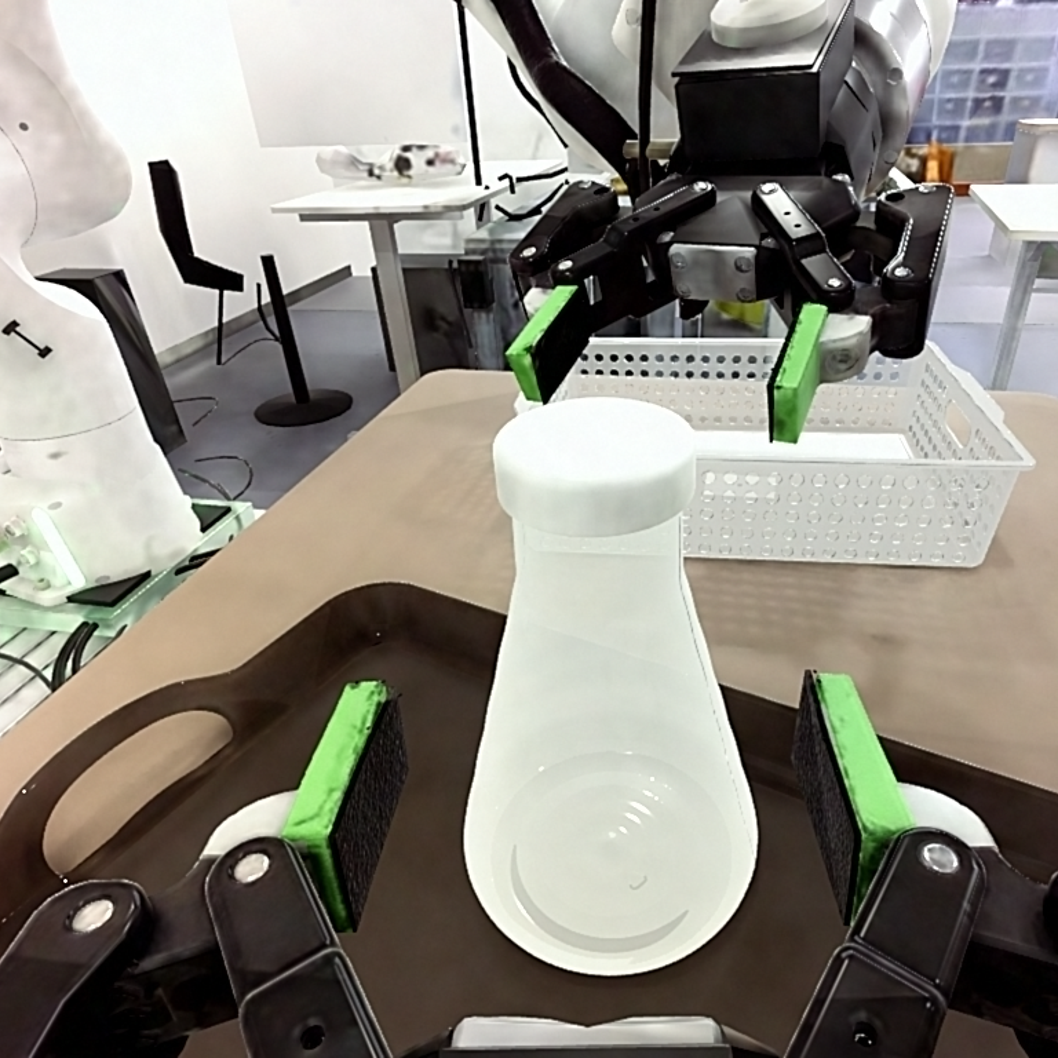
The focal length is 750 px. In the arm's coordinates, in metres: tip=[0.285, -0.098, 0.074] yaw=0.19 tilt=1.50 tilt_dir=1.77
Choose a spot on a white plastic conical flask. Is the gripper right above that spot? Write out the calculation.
White plastic conical flask: at (631, 882)
Where the gripper would land: (615, 1027)
Gap right in the picture ≈ 0.005 m
Gap up in the picture ≈ 0.017 m
Picture right, in the arm's axes = (cos(yaw), sin(yaw)) = (cos(0.19), sin(0.19)) = (0.982, 0.189)
Picture up, in the arm's axes = (-sin(yaw), cos(yaw)) = (-0.189, 0.982)
Move = gap right × picture right + gap up × picture up = 0.005 × (0.982, 0.189) + 0.017 × (-0.189, 0.982) = (0.002, 0.018) m
New position = tip + move = (0.285, -0.098) + (0.002, 0.018) = (0.287, -0.080) m
Length of the move = √(0.002² + 0.018²) = 0.018 m
Lined up (within 0.02 m)? 0.018 < 0.02, so yes
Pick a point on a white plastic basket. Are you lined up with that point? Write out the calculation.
White plastic basket: at (743, 488)
Where the gripper would land: (615, 1027)
Gap right in the picture ≈ 0.076 m
Gap up in the picture ≈ 0.256 m
Picture right, in the arm's axes = (cos(yaw), sin(yaw)) = (cos(0.19), sin(0.19)) = (0.982, 0.189)
Picture up, in the arm's axes = (-sin(yaw), cos(yaw)) = (-0.189, 0.982)
Move = gap right × picture right + gap up × picture up = 0.076 × (0.982, 0.189) + 0.256 × (-0.189, 0.982) = (0.026, 0.266) m
New position = tip + move = (0.285, -0.098) + (0.026, 0.266) = (0.311, 0.168) m
Length of the move = √(0.026² + 0.266²) = 0.267 m
Lined up (within 0.02 m)? 0.267 ≥ 0.02, so no
